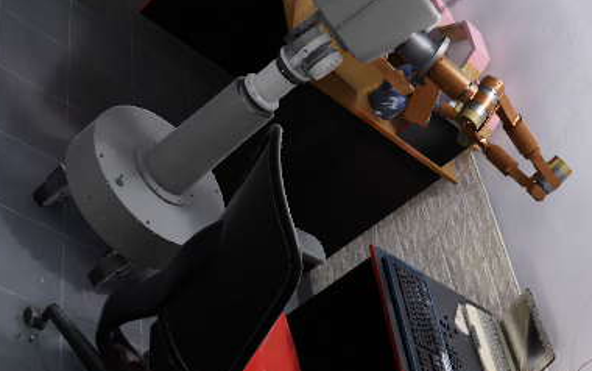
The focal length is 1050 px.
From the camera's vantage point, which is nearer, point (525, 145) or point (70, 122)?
point (525, 145)

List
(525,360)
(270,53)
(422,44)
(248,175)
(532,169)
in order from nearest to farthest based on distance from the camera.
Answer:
1. (248,175)
2. (422,44)
3. (525,360)
4. (532,169)
5. (270,53)

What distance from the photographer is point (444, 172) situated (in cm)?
384.2

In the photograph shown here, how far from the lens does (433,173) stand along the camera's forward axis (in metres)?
3.858

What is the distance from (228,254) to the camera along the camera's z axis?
2.486m

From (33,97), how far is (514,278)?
1.768 meters

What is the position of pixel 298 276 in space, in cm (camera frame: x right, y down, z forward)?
(0.5, 19.6, 227.7)

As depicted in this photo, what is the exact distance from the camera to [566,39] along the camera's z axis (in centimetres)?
383.6

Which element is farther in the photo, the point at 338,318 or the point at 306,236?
the point at 338,318

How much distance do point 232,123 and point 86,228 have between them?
685 mm

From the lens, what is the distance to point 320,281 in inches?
165.11

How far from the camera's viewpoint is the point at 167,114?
169.12 inches

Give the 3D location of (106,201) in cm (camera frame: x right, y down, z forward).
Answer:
(-56.4, 4.8, 316.5)

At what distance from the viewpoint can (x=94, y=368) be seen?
298.9cm

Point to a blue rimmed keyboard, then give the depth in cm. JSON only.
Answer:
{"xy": [418, 325], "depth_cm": 299.8}

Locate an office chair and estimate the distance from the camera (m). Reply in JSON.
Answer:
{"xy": [201, 320], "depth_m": 2.551}

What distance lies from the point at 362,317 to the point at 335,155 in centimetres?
64.6

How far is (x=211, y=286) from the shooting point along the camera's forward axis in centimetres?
252.3

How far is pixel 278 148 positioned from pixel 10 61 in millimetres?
1623

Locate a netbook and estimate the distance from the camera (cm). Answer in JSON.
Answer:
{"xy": [524, 334], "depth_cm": 329.8}
